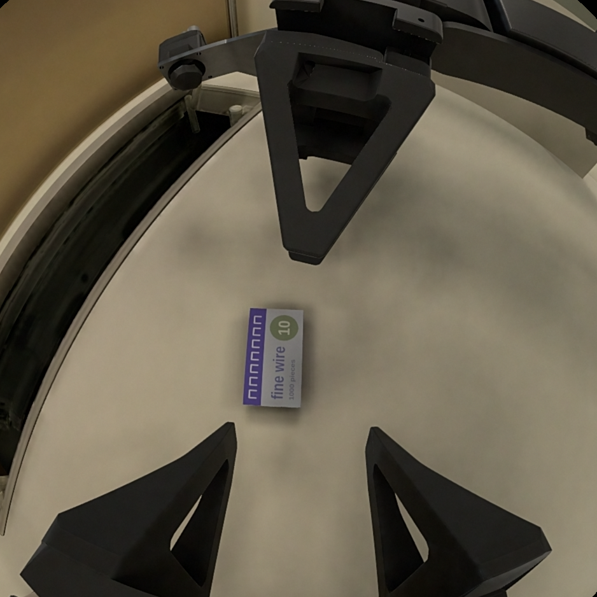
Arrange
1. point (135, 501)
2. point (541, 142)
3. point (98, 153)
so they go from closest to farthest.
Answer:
point (135, 501) < point (98, 153) < point (541, 142)

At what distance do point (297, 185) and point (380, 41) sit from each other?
0.076 metres

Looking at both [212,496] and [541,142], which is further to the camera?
[541,142]

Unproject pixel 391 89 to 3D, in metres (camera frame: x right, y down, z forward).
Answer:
(0.032, -0.071, 0.077)

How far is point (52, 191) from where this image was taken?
0.443 ft

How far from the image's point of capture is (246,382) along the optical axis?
13.5 centimetres

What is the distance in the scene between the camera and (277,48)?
75 millimetres

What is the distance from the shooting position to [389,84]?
76 mm

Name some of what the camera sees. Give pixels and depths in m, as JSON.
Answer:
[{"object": "cable tray", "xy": [73, 183], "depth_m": 0.165}]

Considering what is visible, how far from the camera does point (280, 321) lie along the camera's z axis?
0.148 m

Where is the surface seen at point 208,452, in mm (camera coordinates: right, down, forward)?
(-26, 45, 73)

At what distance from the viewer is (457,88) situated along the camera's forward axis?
293mm

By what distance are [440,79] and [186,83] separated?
1.246 ft

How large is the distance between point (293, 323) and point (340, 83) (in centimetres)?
11.3

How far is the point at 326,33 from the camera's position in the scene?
8.4 centimetres

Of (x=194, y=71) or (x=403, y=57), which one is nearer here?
(x=403, y=57)

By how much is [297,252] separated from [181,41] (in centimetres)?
13.8

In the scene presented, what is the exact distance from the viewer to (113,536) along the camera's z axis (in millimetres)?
31
